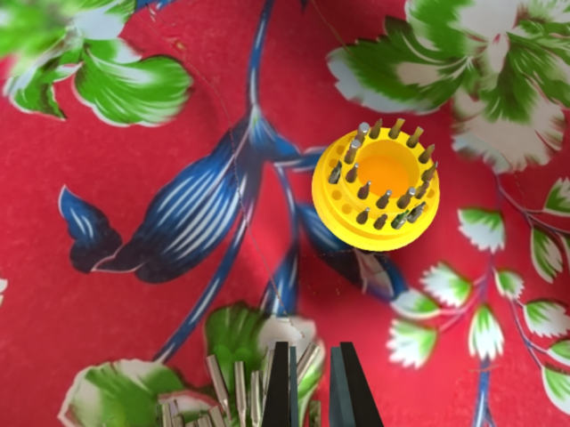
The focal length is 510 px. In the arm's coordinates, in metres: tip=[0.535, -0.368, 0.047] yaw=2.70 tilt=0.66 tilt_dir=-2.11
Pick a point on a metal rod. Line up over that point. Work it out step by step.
Metal rod: at (316, 415)
Spot straight below the gripper: (304, 385)
Gap right in the image ≈ 0.004 m
Gap up in the image ≈ -0.010 m
Image right, in the arm's axes = (cos(yaw), sin(yaw)) = (cos(2.70), sin(2.70)) = (-0.904, 0.427)
Image up, in the arm's axes = (-sin(yaw), cos(yaw)) = (-0.427, -0.904)
Move = gap right * image right + gap up * image up = 0.004 * (-0.904, 0.427) + (-0.010) * (-0.427, -0.904) = (0.001, 0.011) m
New position = tip + move = (0.535, -0.368) + (0.001, 0.011) = (0.536, -0.357) m
Distance to move = sqrt(0.001^2 + 0.011^2) = 0.011 m
Lined up before moving (within 0.02 m)? 0.011 < 0.02, so yes
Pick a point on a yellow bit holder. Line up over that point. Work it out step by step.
Yellow bit holder: at (365, 194)
Spot straight below the gripper: (304, 385)
Gap right in the image ≈ 0.021 m
Gap up in the image ≈ 0.070 m
Image right, in the arm's axes = (cos(yaw), sin(yaw)) = (cos(2.70), sin(2.70)) = (-0.904, 0.427)
Image up, in the arm's axes = (-sin(yaw), cos(yaw)) = (-0.427, -0.904)
Move = gap right * image right + gap up * image up = 0.021 * (-0.904, 0.427) + 0.070 * (-0.427, -0.904) = (-0.049, -0.054) m
New position = tip + move = (0.535, -0.368) + (-0.049, -0.054) = (0.486, -0.422) m
Distance to move = sqrt((-0.049)^2 + (-0.054)^2) = 0.073 m
Lined up before moving (within 0.02 m)? 0.073 >= 0.02, so no
